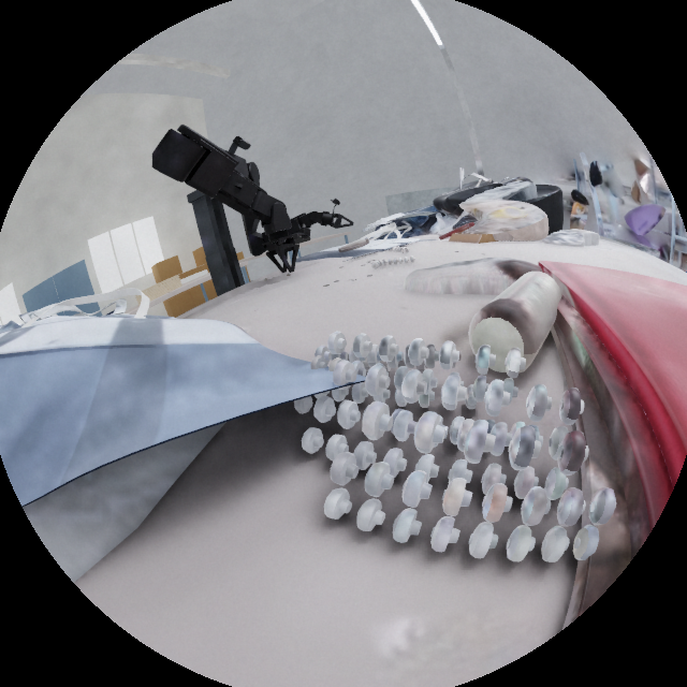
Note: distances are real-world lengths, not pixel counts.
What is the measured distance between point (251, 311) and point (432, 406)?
36.5 cm

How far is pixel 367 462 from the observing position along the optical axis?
10.4cm

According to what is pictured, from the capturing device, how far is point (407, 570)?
0.200 ft

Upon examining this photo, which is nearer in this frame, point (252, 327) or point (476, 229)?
point (252, 327)

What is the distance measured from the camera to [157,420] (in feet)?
0.32

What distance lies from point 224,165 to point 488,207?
0.91 m

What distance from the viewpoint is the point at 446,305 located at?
26.7cm

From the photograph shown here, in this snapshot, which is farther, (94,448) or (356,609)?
(94,448)

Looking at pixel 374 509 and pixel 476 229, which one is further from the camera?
pixel 476 229

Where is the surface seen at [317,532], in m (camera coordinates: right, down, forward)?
(-0.011, 0.079, 0.082)

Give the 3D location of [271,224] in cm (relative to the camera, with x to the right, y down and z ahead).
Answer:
(-19.2, -31.4, 58.8)

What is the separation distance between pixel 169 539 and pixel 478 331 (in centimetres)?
22.1

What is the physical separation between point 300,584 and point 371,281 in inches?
16.53

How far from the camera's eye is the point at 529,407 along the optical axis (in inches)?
3.01

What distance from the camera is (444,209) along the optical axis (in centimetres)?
98.5

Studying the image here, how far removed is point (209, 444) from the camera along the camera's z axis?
14.0 cm

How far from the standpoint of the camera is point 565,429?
0.07 metres

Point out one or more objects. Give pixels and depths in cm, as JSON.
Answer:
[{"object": "black bag", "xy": [443, 201], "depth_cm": 94.2}]
